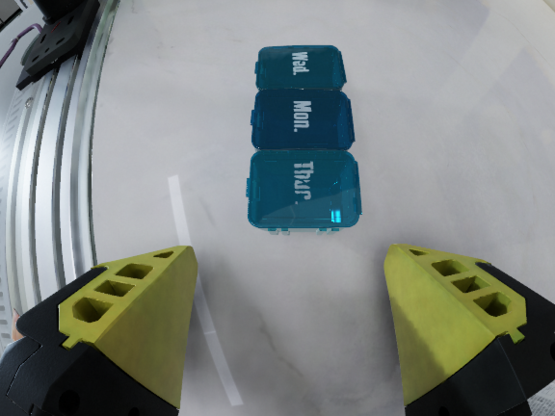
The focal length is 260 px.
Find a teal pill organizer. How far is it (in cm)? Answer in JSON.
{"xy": [292, 166], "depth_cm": 9.2}
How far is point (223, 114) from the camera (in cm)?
13.3
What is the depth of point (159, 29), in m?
0.167
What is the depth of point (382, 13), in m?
0.163
